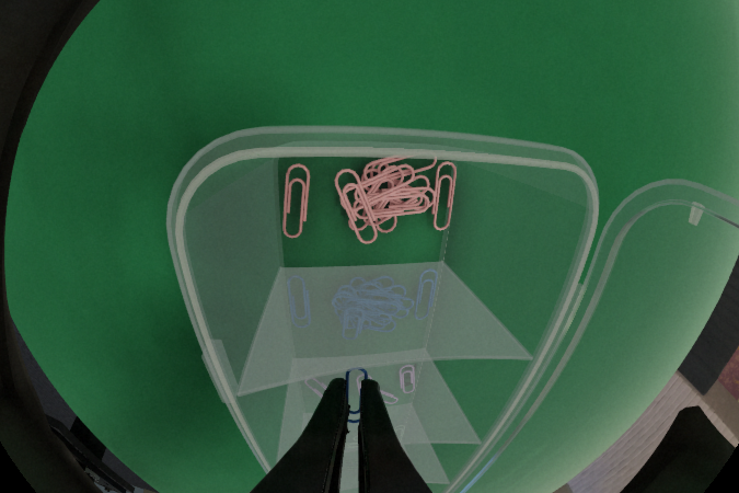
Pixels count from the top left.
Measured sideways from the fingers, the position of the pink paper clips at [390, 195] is 1.2 centimeters to the right.
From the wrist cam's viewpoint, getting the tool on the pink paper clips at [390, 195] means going up.
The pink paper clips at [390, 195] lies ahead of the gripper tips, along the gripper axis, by 3.7 centimeters.
